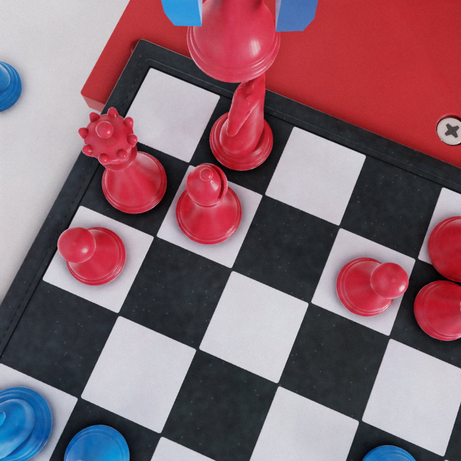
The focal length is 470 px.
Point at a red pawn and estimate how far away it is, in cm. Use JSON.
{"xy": [379, 285], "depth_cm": 10.1}
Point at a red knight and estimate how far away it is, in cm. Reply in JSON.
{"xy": [246, 132], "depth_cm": 11.1}
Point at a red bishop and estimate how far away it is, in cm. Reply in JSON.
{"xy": [198, 218], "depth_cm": 11.3}
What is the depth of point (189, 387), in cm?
11.5
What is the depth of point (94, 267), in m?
0.11
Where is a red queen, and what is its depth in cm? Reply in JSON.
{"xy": [145, 175], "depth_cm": 11.4}
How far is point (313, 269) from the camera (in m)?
0.12
